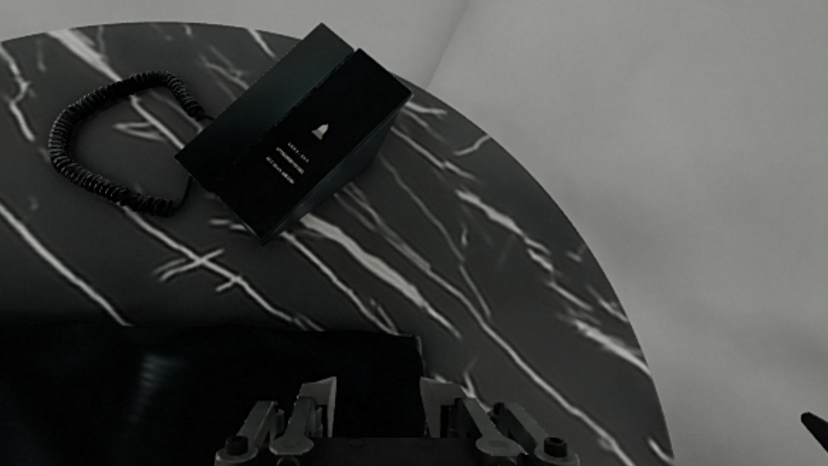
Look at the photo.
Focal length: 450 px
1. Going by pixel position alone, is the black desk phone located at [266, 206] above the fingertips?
yes
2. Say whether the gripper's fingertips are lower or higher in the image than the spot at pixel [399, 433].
higher
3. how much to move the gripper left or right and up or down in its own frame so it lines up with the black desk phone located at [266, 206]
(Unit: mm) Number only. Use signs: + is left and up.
+91, +102
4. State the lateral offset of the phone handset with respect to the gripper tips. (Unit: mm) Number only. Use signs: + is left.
+93
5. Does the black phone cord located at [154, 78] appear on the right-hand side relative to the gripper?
no
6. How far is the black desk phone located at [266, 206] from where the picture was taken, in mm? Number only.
391
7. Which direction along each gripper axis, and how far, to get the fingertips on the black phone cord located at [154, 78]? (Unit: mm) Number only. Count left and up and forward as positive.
+221, +240, +223
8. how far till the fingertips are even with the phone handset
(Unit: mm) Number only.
178
